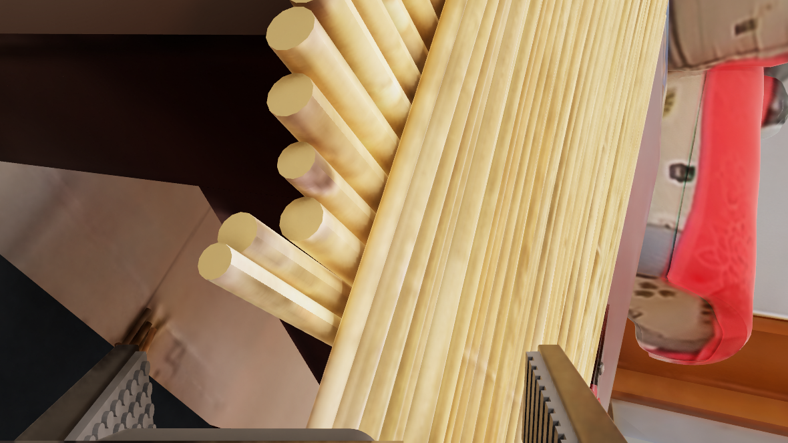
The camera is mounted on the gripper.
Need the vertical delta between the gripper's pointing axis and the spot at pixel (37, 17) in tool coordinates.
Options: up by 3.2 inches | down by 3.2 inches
up by 3.2 inches

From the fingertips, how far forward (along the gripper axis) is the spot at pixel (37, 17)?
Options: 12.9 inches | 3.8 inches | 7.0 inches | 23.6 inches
3.8 inches

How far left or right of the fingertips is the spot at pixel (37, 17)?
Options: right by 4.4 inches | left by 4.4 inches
left by 4.4 inches

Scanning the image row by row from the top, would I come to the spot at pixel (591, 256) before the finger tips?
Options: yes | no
yes

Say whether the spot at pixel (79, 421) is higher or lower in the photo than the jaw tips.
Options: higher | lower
lower

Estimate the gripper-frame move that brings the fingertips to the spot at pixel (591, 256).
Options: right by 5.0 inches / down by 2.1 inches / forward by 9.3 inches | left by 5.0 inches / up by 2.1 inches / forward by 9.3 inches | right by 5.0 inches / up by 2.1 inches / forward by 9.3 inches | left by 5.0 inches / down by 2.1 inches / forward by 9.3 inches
right by 5.0 inches / down by 2.1 inches / forward by 9.3 inches

